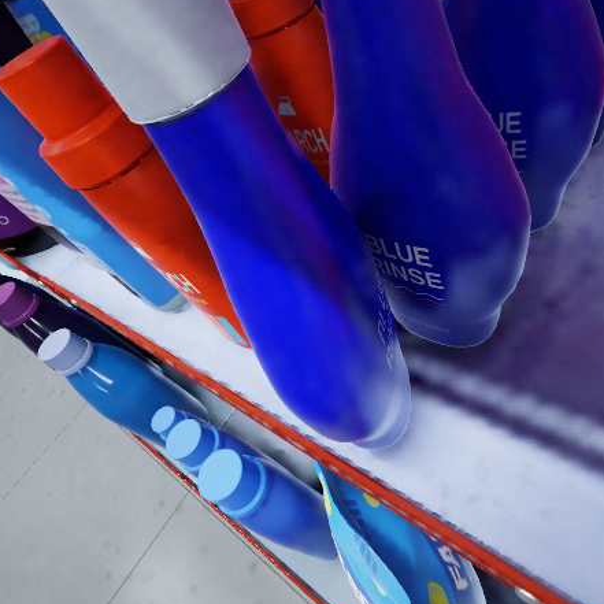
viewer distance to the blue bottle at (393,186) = 0.13 metres
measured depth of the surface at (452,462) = 0.17 metres
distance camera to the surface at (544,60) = 0.15 metres
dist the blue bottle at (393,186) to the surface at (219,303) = 0.12 metres
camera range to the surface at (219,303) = 0.21 metres
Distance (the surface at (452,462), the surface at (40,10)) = 0.30 metres
